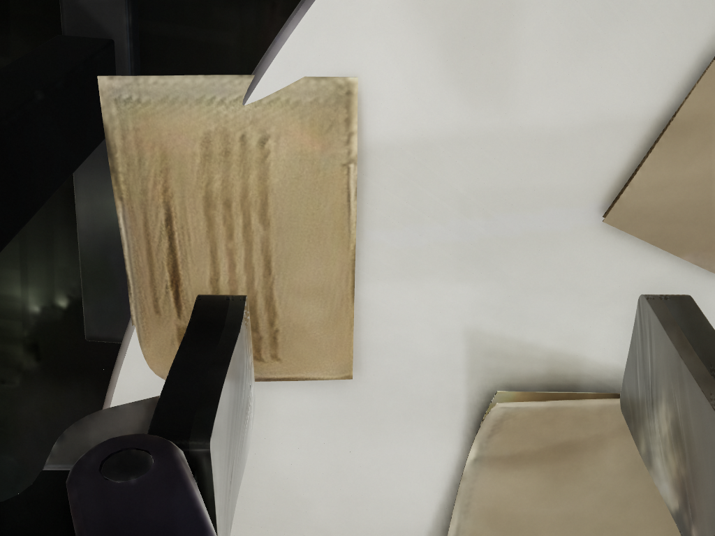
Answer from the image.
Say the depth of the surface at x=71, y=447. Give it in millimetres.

Depth: 95 mm.

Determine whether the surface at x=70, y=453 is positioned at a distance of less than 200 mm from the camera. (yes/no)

Yes.

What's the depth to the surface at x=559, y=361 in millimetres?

178 mm from the camera.

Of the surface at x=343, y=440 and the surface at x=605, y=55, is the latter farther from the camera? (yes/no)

No.

